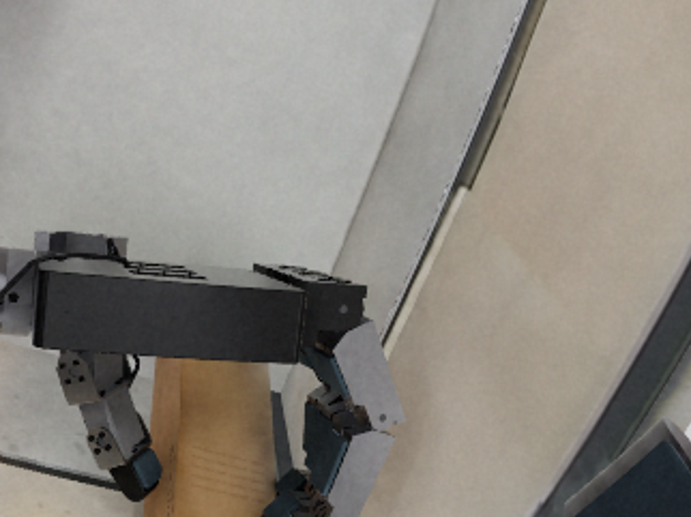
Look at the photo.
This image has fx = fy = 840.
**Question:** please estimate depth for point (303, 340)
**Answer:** 388 millimeters

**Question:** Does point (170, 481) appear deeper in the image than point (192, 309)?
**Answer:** yes

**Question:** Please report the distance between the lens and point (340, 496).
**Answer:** 403 millimeters

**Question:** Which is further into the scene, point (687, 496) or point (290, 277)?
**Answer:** point (290, 277)

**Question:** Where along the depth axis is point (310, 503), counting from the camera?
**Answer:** 439 millimeters

